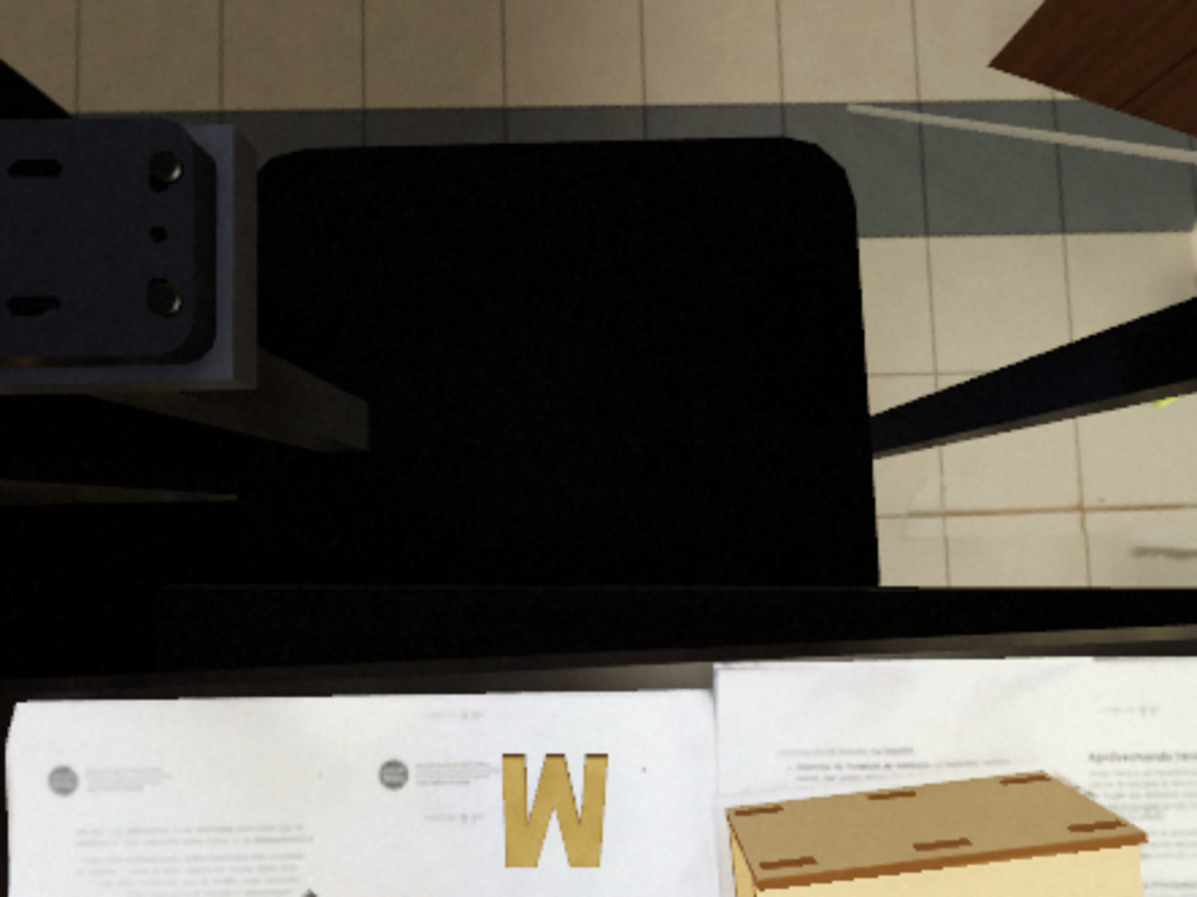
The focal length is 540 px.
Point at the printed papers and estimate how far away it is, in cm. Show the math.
Location: (271, 809)
Edges: (11, 860), (718, 860)
Apparent size = 718 − 11 = 707 px
Physical size ≈ 21.0 cm
Distance from the camera = focal length × physical size ÷ apparent size = 540 × 21.0 ÷ 707 = 16.0 cm
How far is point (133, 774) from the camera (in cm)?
16.2
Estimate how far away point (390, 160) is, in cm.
49.2
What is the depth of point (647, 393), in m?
0.486
